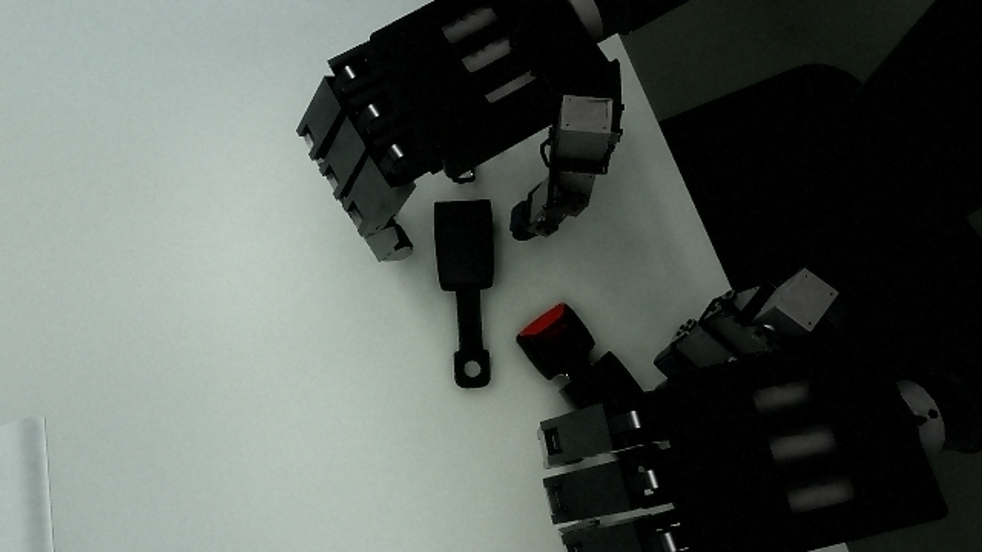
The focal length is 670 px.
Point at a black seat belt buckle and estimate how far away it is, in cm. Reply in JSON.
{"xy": [471, 239], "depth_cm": 56.4}
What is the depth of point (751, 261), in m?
0.864
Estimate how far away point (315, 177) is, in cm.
61.7
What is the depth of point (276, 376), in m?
0.552
